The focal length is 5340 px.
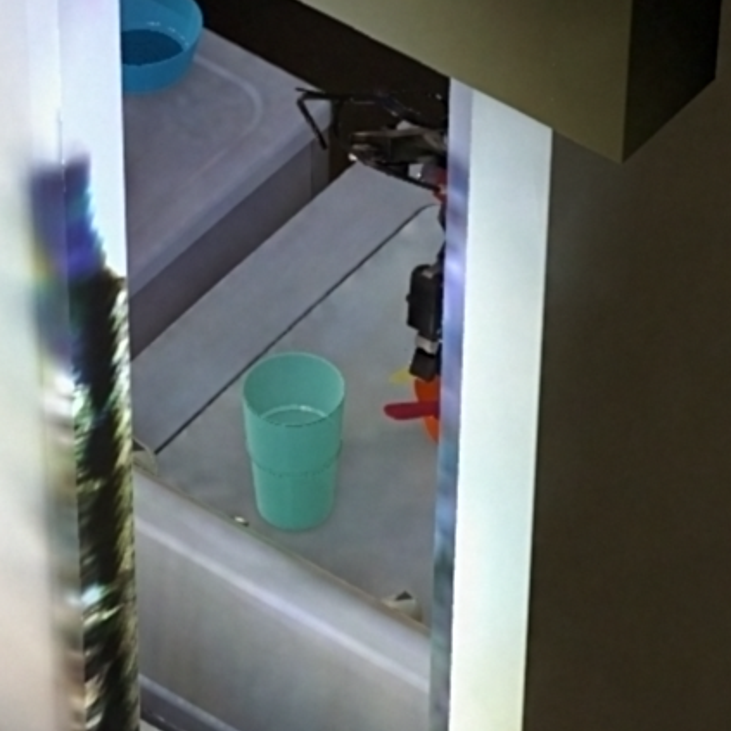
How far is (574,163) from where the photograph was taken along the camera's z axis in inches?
129.37

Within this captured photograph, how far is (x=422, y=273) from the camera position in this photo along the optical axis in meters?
4.286

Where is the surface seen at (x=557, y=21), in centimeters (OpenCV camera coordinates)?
(11.4, -20.4, 317.7)

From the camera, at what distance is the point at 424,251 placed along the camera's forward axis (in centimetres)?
476.5

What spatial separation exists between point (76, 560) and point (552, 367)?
24.67 inches

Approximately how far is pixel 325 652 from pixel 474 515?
71.9 cm

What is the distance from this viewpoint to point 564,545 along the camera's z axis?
3541 mm

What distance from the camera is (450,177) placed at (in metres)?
3.346

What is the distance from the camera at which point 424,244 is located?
15.654 feet

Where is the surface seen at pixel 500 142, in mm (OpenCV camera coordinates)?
(83, -137, 3276)

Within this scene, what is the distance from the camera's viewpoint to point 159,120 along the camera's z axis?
16.026 feet

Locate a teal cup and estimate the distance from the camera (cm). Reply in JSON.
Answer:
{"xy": [303, 483], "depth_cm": 447.8}

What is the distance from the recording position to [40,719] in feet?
13.313

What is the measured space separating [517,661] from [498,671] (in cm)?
2.6
